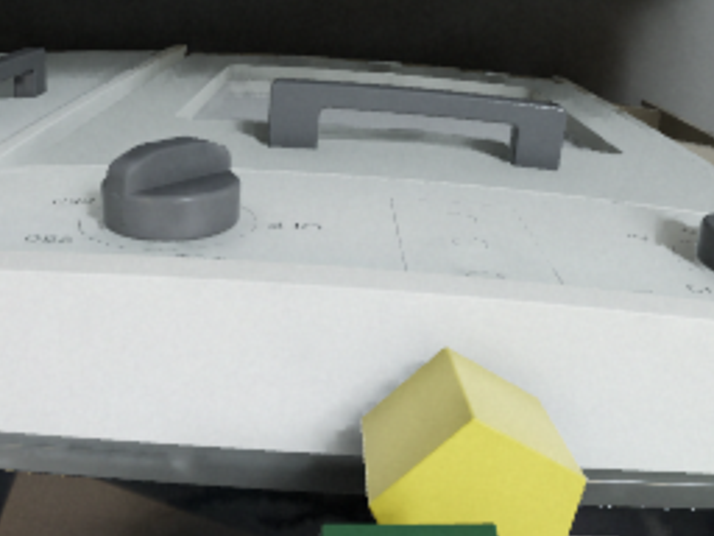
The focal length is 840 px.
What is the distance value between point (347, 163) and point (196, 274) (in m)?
0.15

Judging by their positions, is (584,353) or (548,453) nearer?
(548,453)

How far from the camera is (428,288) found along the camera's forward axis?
176mm

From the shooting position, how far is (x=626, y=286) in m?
0.21

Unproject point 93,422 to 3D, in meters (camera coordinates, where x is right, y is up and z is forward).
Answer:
(-0.061, -0.034, 0.183)

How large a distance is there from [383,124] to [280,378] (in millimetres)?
295

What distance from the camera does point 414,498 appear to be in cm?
14.3

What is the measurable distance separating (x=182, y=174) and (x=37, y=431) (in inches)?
3.17

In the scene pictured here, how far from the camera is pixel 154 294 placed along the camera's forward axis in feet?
0.56

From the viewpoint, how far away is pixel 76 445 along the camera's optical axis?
181 mm

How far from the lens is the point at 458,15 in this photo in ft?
2.25

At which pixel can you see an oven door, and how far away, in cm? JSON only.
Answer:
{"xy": [492, 146], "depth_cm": 37.0}

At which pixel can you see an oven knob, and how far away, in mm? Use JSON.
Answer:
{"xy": [193, 182], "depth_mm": 225}

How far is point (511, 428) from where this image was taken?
0.15 m

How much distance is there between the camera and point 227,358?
7.00 inches

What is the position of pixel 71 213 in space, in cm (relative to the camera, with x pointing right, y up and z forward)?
(-8.4, 1.8, 23.7)

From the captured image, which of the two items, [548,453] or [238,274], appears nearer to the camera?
[548,453]

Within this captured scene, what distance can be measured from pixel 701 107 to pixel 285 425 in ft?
2.13
